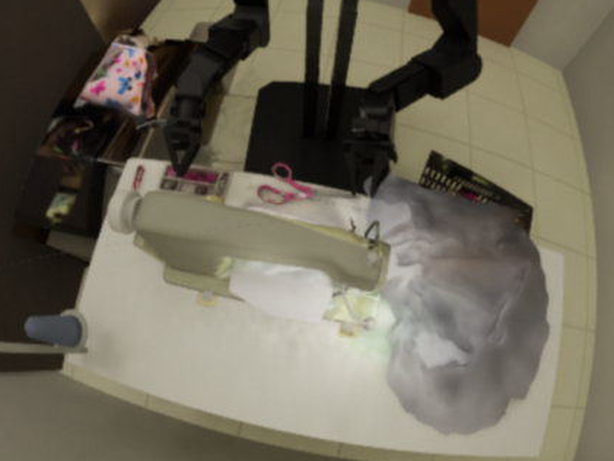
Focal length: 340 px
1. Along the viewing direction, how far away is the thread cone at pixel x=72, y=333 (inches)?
Around 19.8 inches.
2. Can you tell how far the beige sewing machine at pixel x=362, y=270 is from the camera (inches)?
Around 19.4 inches.
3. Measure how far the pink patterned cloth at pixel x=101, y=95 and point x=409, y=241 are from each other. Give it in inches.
Around 40.0 inches.
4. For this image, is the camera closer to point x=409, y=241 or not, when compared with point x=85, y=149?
Yes.
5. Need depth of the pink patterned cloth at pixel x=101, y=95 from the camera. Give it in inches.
Around 35.5 inches.
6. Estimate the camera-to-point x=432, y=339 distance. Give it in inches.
Around 25.3 inches.
